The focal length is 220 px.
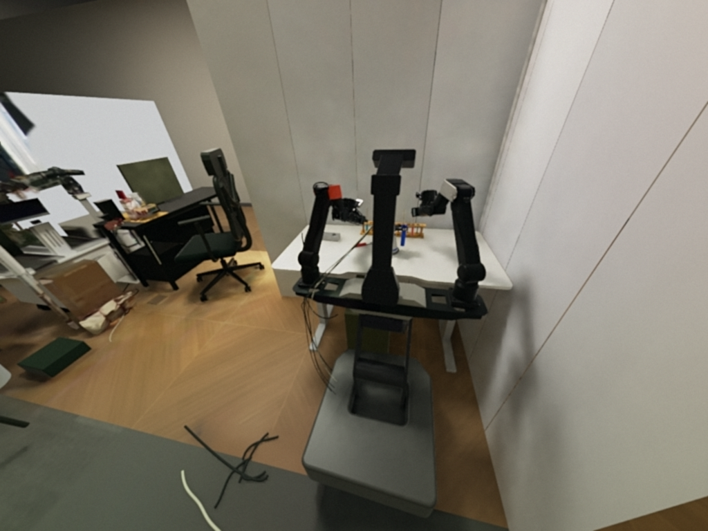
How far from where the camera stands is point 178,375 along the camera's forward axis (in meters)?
1.501

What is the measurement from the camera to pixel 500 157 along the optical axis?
47.10 inches

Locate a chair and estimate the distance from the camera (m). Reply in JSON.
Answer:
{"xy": [220, 242], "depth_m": 2.075}

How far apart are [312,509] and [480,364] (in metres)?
1.083

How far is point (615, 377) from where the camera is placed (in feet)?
1.679

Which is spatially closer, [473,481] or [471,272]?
[471,272]

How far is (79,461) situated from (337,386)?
1.379 meters

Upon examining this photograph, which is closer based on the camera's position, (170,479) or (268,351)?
(170,479)

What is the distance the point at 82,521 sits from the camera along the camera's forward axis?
0.953m

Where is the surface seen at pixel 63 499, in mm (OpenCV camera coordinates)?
(-1335, 1077, 1013)

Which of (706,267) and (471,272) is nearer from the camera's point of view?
(706,267)

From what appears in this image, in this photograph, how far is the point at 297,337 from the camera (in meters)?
1.724

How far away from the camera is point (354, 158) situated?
4.446 ft

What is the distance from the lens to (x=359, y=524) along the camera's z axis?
2.995 feet

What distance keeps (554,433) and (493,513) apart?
0.570 meters

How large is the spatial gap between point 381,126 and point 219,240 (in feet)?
5.822

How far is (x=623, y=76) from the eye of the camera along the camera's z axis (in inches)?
21.44

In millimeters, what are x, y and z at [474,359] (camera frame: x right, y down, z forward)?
(749, 586, 1368)
